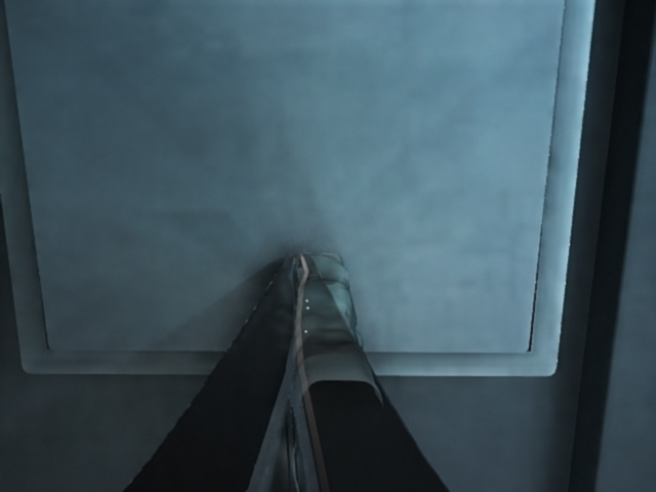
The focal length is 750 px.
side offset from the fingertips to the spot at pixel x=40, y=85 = 36 millimeters left
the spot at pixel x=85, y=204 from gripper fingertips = 34 millimeters
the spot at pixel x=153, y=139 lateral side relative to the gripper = left
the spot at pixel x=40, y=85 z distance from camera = 104 millimeters
